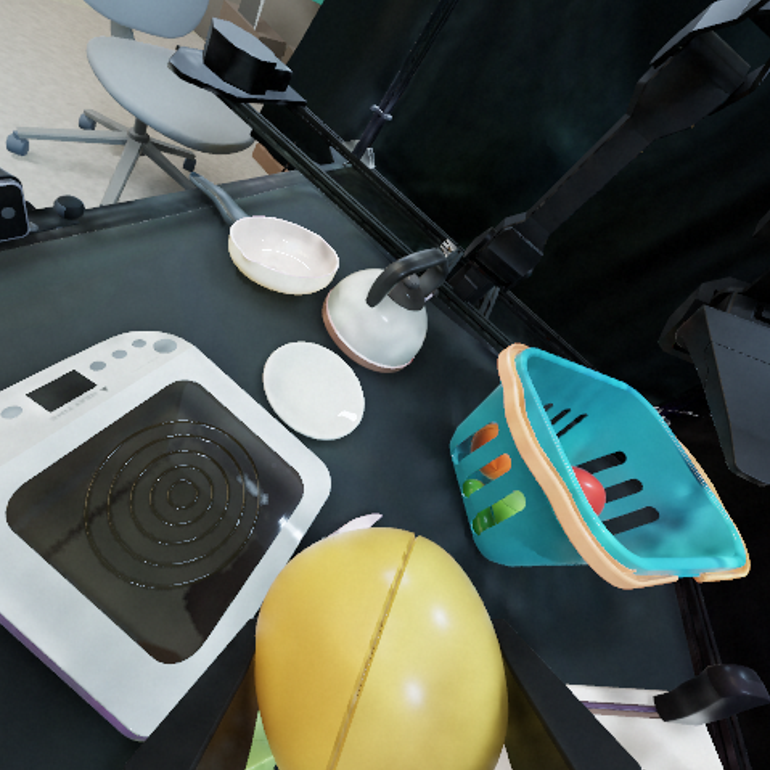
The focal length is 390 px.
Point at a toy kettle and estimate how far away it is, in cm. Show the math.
Pixel: (367, 339)
Edges: (378, 268), (409, 363)
Size in pixels = sqrt((409 - 378)^2 + (363 - 268)^2) = 100 px
Physical size ≈ 10.9 cm
Depth = focal length * physical size / size in pixels = 390 * 10.9 / 100 = 42.5 cm
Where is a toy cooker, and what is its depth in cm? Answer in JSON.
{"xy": [92, 532], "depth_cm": 18.5}
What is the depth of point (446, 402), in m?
0.452
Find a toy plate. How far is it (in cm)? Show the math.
Pixel: (330, 407)
Edges: (274, 352), (353, 430)
Size in pixels = sqrt((353 - 274)^2 + (430 - 352)^2) = 111 px
Physical size ≈ 9.8 cm
Depth = focal length * physical size / size in pixels = 390 * 9.8 / 111 = 34.4 cm
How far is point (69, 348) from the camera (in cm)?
26.3
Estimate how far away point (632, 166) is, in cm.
64.9
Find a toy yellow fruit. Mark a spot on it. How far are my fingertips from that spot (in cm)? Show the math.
Where the fingertips would meet: at (367, 637), depth ≈ 9.1 cm
Toy yellow fruit: at (344, 716), depth ≈ 6.3 cm
Ahead = object depth - fingertip depth = 6.3 - 9.1 = -2.8 cm
Right of the fingertips ≈ -0.4 cm
Down from the fingertips ≈ -1.0 cm
Straight-line distance = sqrt(ahead^2 + right^2 + down^2) = sqrt((-2.8)^2 + (-0.4)^2 + (-1.0)^2) = 3.0 cm
